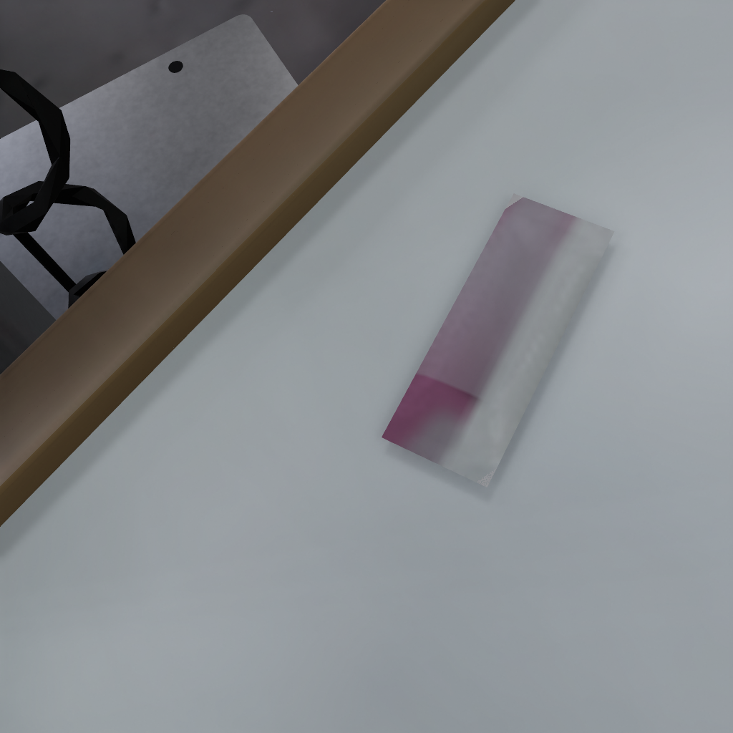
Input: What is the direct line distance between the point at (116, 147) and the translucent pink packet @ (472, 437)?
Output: 0.451 metres
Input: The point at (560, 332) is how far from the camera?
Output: 0.239 metres
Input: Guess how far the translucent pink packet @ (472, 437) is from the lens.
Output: 0.230 metres
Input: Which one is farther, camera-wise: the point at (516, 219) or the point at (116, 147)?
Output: the point at (116, 147)
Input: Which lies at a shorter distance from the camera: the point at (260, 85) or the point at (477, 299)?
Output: the point at (477, 299)
